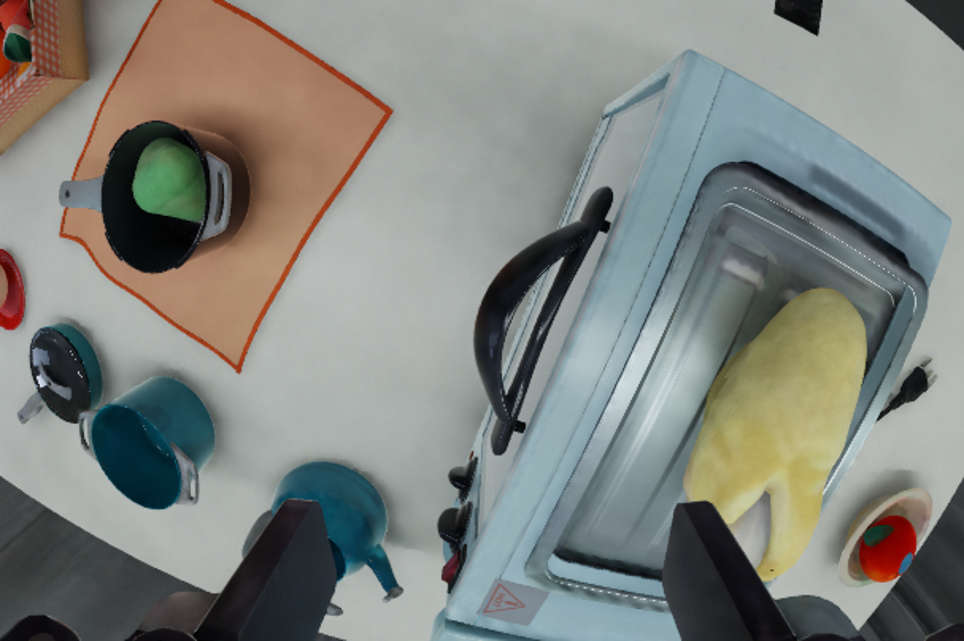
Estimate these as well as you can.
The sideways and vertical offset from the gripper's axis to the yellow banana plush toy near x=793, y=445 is 0.109m right and 0.022m down.
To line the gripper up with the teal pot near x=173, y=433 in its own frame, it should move 0.295m left and 0.121m down.
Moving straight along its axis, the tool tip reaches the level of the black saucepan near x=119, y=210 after 0.253m.
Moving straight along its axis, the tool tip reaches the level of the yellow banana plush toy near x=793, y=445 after 0.068m.
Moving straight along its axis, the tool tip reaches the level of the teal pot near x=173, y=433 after 0.256m.
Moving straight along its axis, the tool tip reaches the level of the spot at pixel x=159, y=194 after 0.244m.
